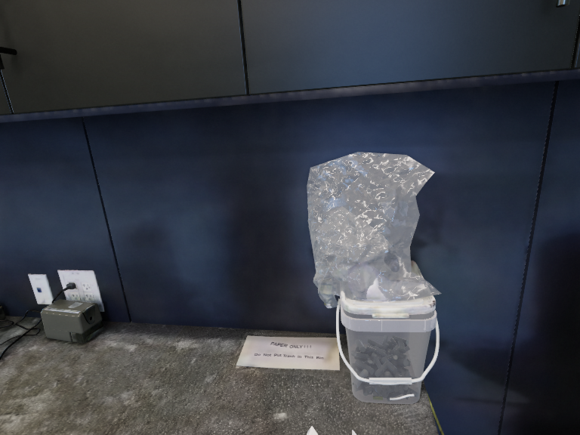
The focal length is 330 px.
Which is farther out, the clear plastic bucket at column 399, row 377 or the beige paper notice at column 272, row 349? the beige paper notice
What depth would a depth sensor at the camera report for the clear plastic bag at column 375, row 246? Approximately 68.5 cm.
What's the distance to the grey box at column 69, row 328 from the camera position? It's 99.9 cm away.
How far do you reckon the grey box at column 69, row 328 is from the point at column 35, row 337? I get 15.6 cm.
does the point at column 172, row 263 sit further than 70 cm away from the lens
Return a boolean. true
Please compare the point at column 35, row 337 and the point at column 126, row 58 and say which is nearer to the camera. That's the point at column 126, row 58.
